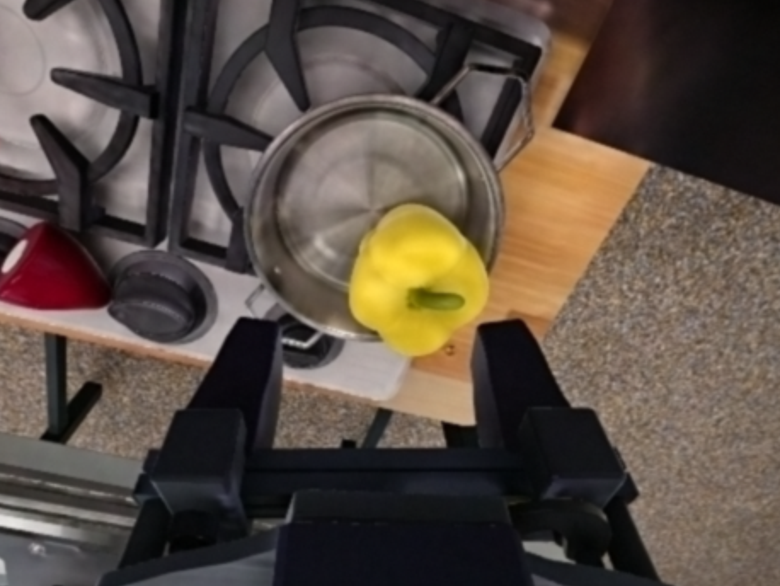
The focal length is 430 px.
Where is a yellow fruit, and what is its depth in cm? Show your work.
Pixel: (411, 283)
Opposite edges: (369, 326), (461, 235)
Size in pixels = √((461 − 369)² + (326 − 235)²) = 129 px
Actual size ≈ 4.5 cm
Depth = focal length × actual size / size in pixels = 430 × 4.5 / 129 = 15.0 cm
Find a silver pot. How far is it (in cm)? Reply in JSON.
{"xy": [324, 162], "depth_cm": 18.1}
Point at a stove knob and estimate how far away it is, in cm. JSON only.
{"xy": [169, 317], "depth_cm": 21.9}
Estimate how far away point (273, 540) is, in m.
0.063
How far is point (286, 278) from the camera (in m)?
0.189
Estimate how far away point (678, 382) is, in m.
0.968
